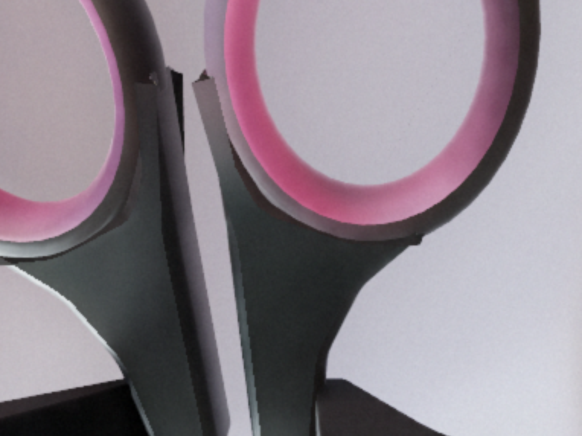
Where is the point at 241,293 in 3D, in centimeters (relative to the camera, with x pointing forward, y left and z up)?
(5.9, 0.5, -0.7)

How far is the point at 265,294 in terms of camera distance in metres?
0.06

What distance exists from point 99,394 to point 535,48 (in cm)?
4.8

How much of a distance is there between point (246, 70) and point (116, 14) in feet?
0.04

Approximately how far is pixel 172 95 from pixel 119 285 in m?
0.02

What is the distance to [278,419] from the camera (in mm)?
63

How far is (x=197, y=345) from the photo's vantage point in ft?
0.20

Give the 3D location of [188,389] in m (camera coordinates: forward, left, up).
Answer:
(0.063, 0.010, -0.018)

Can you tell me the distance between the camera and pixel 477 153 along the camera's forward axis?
0.05 meters

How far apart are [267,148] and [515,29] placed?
0.02 metres

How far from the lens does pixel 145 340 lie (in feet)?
0.20

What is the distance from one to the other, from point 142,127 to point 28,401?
0.079 ft

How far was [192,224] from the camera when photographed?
0.06m

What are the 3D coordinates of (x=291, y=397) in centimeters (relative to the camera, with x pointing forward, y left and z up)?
(6.2, 0.0, -1.8)

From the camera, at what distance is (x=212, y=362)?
66mm

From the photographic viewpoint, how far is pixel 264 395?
2.45 inches

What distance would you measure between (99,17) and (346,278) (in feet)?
0.10

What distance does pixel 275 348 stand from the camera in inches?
2.37
